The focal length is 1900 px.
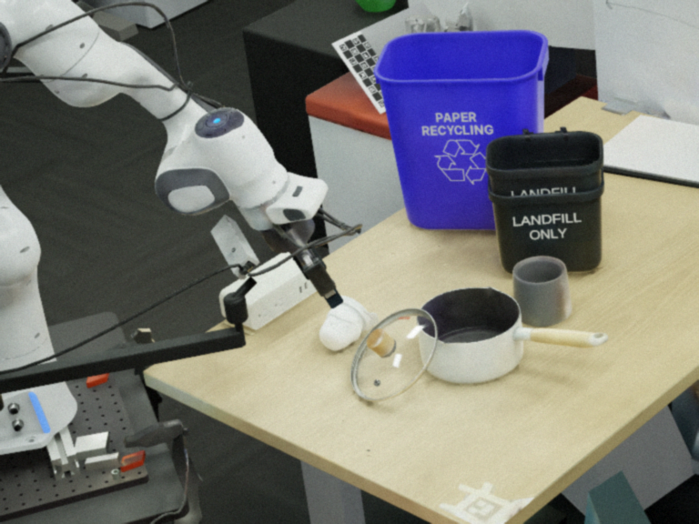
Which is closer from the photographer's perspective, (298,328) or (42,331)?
(42,331)

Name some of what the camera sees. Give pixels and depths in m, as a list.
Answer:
- dark gray cup (548,285): 3.030 m
- clear glass lid (399,346): 2.928 m
- white pot (491,337): 3.049 m

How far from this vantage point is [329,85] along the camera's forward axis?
4.375 meters

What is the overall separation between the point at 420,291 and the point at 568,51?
1.181 m

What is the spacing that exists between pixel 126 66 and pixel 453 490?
0.758 m

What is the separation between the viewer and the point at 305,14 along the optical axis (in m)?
4.740

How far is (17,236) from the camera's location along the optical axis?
8.740 feet

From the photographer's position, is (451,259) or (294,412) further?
(451,259)

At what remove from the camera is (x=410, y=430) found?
2.862m

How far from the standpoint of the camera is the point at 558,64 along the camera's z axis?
4.189 metres

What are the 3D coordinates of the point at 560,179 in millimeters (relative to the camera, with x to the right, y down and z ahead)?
(342, -134, 3086)

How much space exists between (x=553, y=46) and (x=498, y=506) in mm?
1706

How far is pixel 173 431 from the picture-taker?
2891 millimetres

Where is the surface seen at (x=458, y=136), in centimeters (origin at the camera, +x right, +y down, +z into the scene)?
(18.6, -21.4, 325.1)

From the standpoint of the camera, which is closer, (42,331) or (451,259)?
(42,331)

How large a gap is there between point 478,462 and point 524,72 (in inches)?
34.09

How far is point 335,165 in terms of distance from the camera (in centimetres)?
438.6

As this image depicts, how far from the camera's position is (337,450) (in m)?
2.840
